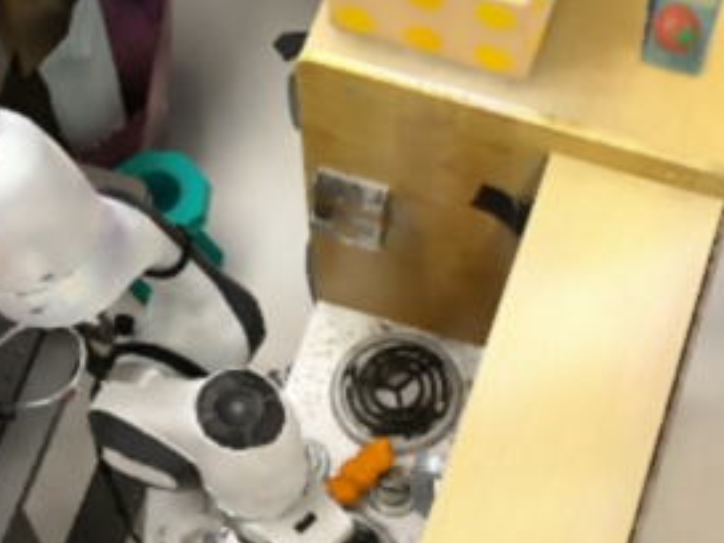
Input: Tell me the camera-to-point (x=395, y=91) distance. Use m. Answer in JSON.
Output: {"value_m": 1.70}
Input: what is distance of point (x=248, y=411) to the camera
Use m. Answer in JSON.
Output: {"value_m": 1.62}
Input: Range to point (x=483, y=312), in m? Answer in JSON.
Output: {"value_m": 2.02}
